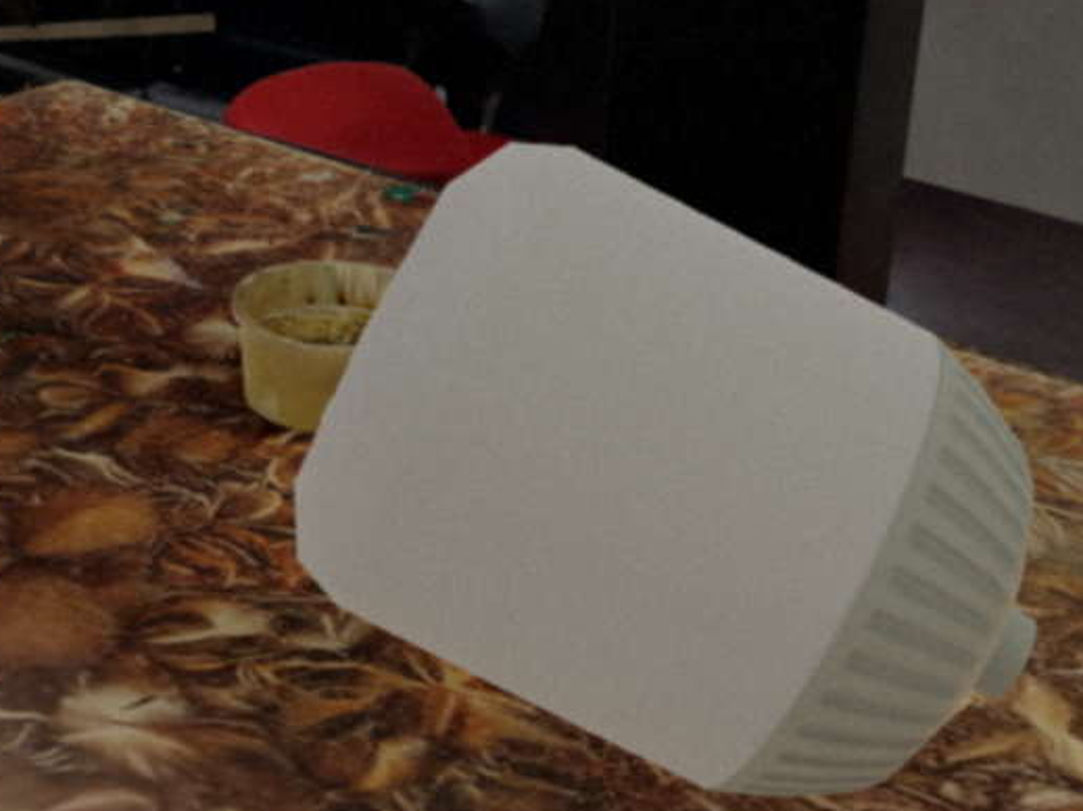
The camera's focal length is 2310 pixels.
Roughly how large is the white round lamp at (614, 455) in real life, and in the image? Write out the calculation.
Physical span ≈ 18.4 cm
Endpoints: (363, 330), (1026, 661)
Span in the image = sqrt((1026 - 363)^2 + (661 - 330)^2) = 741 px
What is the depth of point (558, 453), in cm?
50.7
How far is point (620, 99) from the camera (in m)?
1.343
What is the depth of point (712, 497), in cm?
51.0
